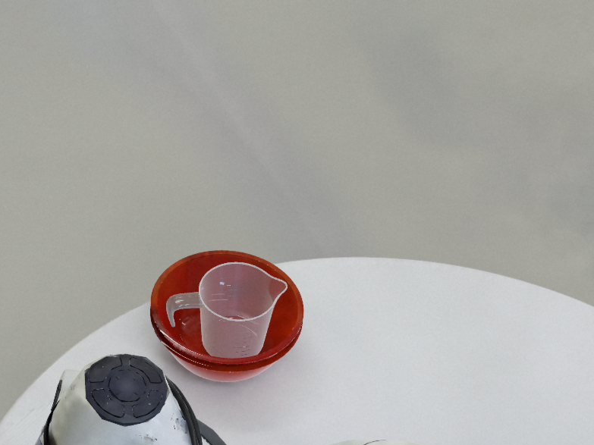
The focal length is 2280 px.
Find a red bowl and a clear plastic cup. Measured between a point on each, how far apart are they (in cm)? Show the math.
Red bowl: pixel (186, 362), depth ≈ 240.6 cm
Clear plastic cup: pixel (225, 314), depth ≈ 247.4 cm
Difference in the image plane ≈ 6.9 cm
Depth difference = 247.4 - 240.6 = 6.8 cm
Total distance = sqrt(difference in the image plane^2 + depth difference^2) = sqrt(6.9^2 + 6.8^2) = 9.7 cm
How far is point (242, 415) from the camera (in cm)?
241.6
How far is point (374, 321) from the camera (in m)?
2.513
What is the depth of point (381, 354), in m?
2.480
